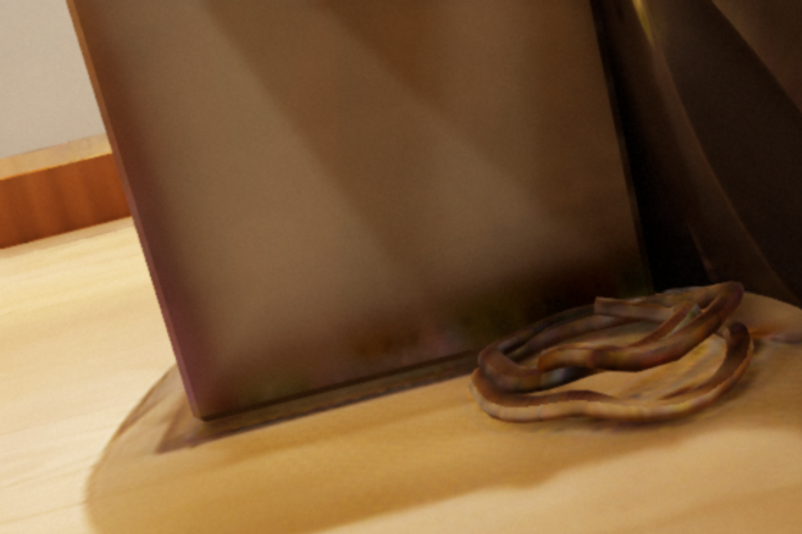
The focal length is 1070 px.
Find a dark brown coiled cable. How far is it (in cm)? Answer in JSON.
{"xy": [720, 301], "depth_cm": 29.5}
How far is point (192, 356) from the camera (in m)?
0.36
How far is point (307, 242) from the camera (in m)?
0.35
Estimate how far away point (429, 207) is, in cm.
35.5
